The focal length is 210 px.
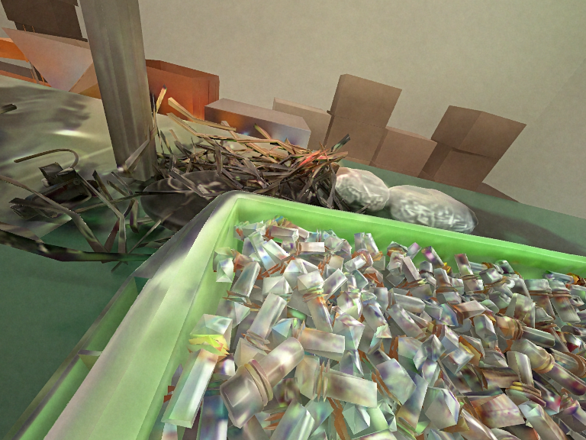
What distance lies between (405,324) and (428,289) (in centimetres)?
4.5

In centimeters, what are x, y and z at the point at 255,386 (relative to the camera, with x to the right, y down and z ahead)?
(-1.2, 5.4, 6.8)

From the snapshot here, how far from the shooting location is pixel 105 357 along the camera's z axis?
64 mm

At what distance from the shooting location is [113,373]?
0.200 feet

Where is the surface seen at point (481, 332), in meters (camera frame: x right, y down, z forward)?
(0.120, 0.072, 0.134)

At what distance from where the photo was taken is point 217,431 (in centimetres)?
6.4

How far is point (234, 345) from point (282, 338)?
0.027m

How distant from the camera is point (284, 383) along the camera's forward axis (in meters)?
0.079

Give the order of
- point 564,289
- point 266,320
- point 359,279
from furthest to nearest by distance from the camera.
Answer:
point 564,289
point 359,279
point 266,320

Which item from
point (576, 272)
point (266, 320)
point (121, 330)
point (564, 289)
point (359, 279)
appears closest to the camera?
point (121, 330)

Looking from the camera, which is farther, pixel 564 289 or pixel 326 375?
pixel 564 289

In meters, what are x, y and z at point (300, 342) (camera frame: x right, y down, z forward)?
(0.003, 0.050, 0.086)

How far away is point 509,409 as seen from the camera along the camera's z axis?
3.85 inches

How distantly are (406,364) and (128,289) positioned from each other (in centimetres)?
13.0

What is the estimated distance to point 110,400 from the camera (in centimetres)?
5.6

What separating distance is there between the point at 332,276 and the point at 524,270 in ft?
0.717

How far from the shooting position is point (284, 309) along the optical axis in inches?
4.09

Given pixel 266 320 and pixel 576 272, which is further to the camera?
pixel 576 272

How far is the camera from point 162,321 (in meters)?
0.075

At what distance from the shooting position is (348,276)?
5.37 inches

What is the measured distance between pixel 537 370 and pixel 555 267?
13.7cm

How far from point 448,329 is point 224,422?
4.81 inches

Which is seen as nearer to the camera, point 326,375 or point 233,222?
point 326,375
